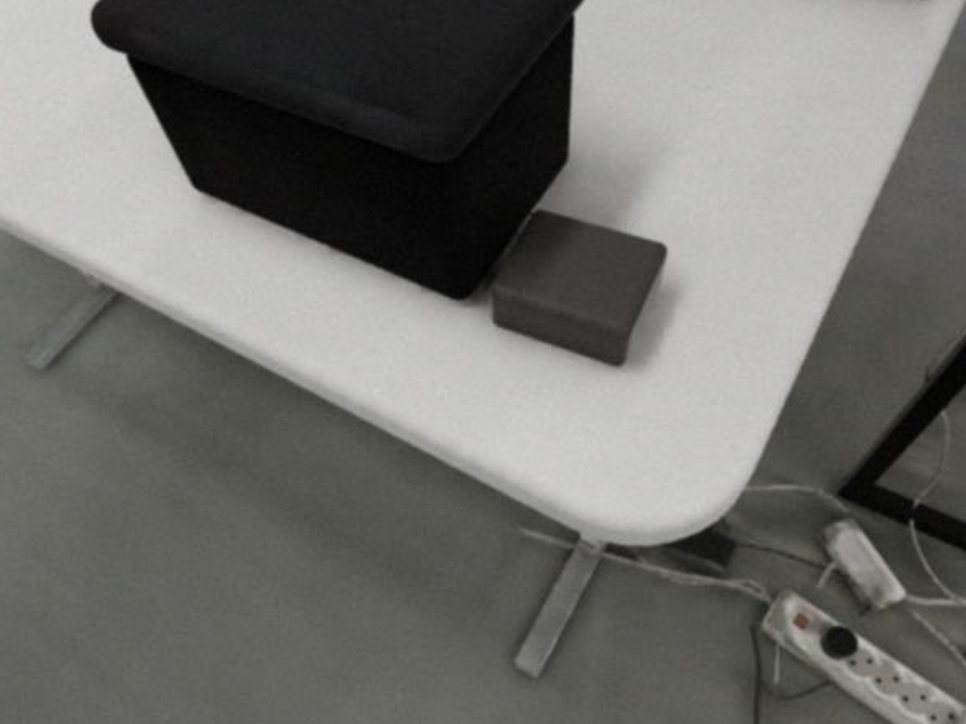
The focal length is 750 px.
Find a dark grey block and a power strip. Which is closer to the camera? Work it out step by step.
Dark grey block: at (568, 306), depth ≈ 29.6 cm
Power strip: at (892, 697), depth ≈ 85.2 cm
Compare the depths: 29.6 < 85.2
Answer: dark grey block
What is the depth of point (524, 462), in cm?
29.3
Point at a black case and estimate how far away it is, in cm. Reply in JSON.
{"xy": [464, 34], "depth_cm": 26.7}
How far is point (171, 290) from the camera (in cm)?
36.6
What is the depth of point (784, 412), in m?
1.091
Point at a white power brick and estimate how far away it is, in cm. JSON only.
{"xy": [882, 584], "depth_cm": 92.7}
